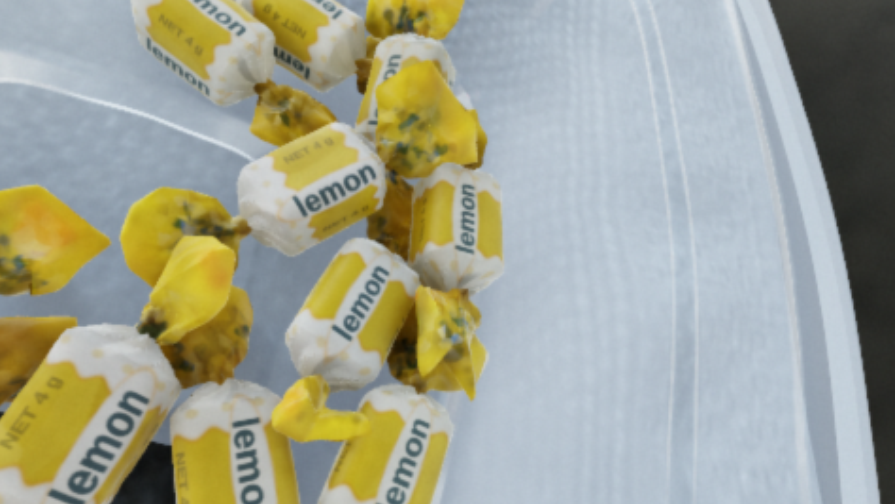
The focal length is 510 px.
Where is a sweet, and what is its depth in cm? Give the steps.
Pixel: (371, 304)
Endpoints: (306, 299), (400, 329)
Size in the image = sqrt((400 - 306)^2 + (329 - 299)^2) = 99 px
Actual size: about 1.5 cm
Depth = focal length * actual size / size in the image = 510 * 1.5 / 99 = 7.7 cm
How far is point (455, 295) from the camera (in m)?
0.09
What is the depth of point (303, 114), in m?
0.09
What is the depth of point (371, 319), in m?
0.08
